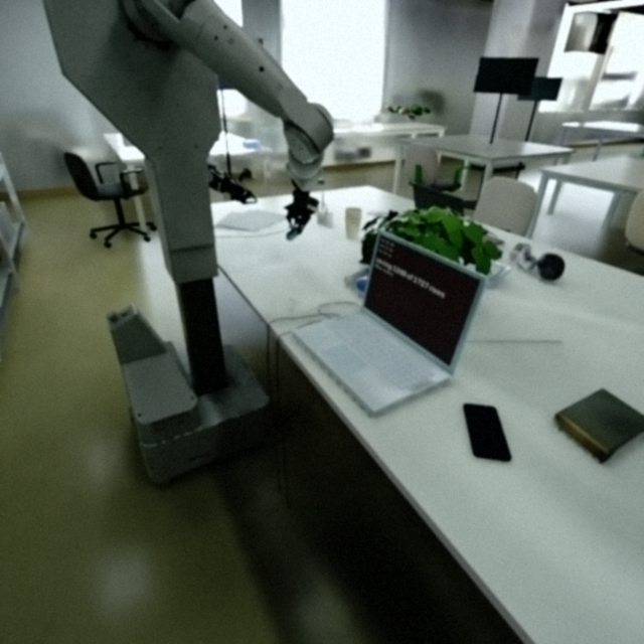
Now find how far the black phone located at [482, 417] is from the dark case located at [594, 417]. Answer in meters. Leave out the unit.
0.22
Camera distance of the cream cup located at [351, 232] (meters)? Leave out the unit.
1.80
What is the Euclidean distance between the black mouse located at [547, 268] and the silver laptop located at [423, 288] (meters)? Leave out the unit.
0.70
